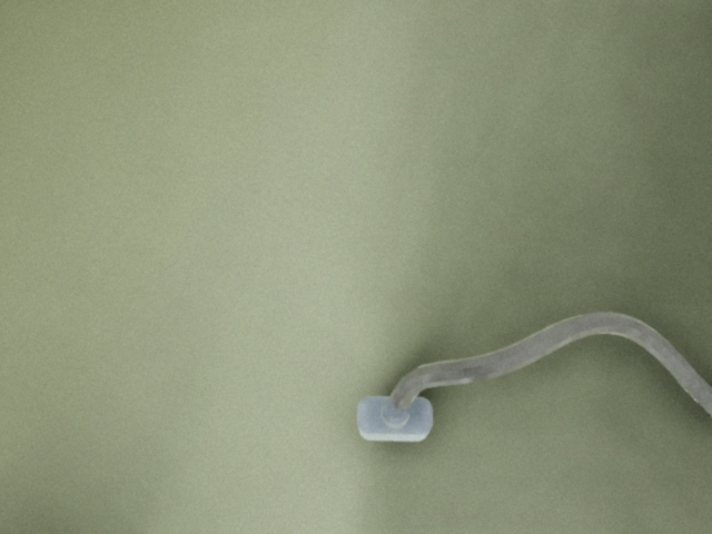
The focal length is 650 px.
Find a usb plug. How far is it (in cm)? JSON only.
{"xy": [378, 417], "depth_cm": 12.3}
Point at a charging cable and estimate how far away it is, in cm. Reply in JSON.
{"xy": [438, 374], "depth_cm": 10.9}
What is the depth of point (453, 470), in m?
0.15
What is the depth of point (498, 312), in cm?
15.7
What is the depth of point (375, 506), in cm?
14.5
